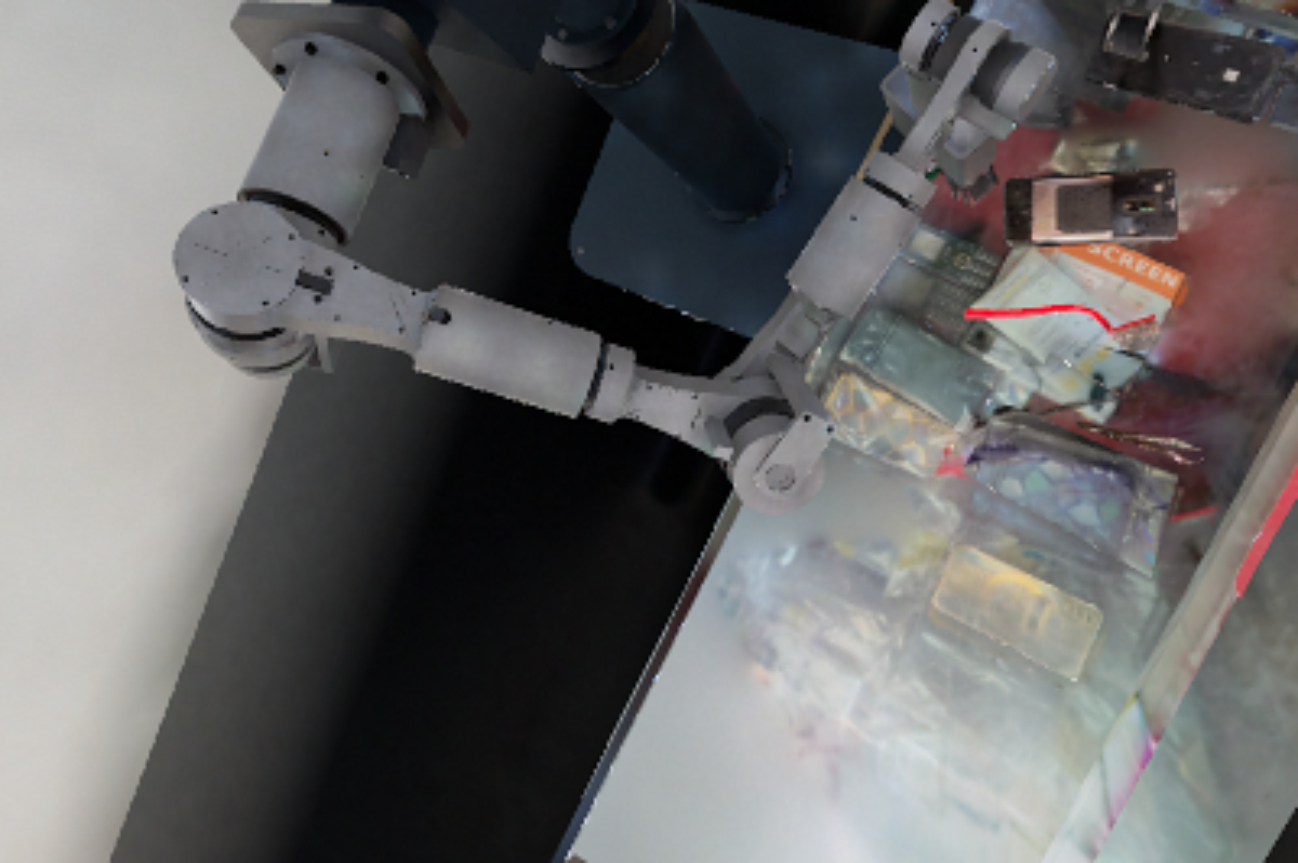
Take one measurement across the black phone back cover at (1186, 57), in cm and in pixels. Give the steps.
Physical size ≈ 7.8 cm
Edges: (1175, 103), (1194, 26)
Size in pixels = sqrt((1194 - 1175)^2 + (103 - 26)^2) = 79 px
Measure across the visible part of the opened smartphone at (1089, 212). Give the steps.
Physical size ≈ 7.1 cm
Edges: (1088, 172), (1091, 242)
Size in pixels = sqrt((1091 - 1088)^2 + (242 - 172)^2) = 70 px
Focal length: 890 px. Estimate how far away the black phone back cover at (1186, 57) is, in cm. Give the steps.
Depth = focal length * physical size / size in pixels = 890 * 7.8 / 79 = 87.9 cm
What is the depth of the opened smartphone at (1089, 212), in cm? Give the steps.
Depth = focal length * physical size / size in pixels = 890 * 7.1 / 70 = 90.3 cm
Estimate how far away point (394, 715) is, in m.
2.00
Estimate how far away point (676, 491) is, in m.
1.81
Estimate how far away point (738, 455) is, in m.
0.57
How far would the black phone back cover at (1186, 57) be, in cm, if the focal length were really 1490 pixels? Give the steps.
Depth = focal length * physical size / size in pixels = 1490 * 7.8 / 79 = 147.1 cm
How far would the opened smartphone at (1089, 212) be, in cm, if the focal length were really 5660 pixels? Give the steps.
Depth = focal length * physical size / size in pixels = 5660 * 7.1 / 70 = 574.1 cm
